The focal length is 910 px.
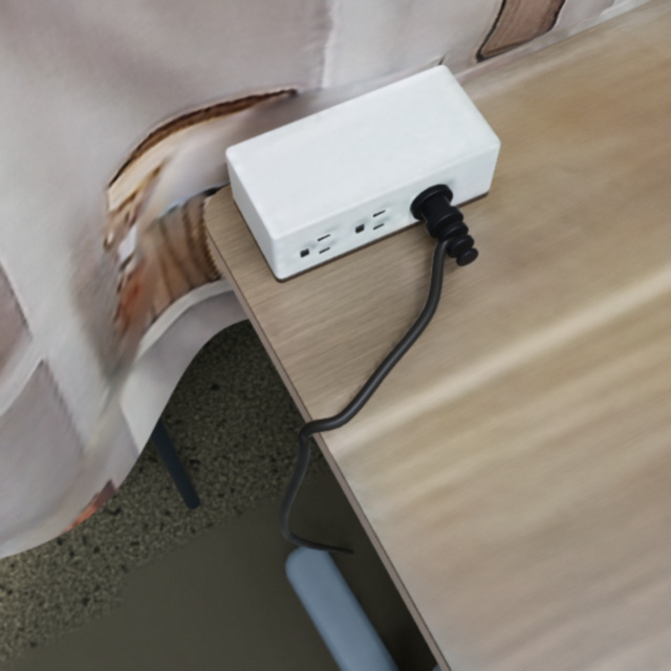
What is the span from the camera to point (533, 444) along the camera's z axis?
0.461 meters

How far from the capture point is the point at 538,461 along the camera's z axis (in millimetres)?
457

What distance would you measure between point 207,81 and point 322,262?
115mm

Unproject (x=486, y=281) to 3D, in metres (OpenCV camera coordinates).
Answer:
(0.084, -0.030, 0.503)

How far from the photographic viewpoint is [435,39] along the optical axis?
495 millimetres

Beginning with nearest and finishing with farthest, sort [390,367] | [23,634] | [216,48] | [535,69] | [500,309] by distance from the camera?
[216,48]
[390,367]
[500,309]
[535,69]
[23,634]

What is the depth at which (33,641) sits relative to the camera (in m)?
1.239

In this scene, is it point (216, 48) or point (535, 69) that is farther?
point (535, 69)

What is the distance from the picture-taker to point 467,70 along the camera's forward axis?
565mm

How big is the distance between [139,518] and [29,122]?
40.09 inches

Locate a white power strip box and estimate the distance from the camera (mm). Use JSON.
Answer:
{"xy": [339, 189], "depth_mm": 474}

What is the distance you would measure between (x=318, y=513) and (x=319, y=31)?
0.959 meters

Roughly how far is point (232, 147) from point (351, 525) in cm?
90.7

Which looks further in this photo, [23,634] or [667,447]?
[23,634]

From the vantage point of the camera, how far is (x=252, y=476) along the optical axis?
1342 mm

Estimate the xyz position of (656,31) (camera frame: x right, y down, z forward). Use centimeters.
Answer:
(20.6, -19.5, 58.5)

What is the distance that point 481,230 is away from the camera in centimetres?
51.8

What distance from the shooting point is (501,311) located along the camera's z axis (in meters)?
0.495
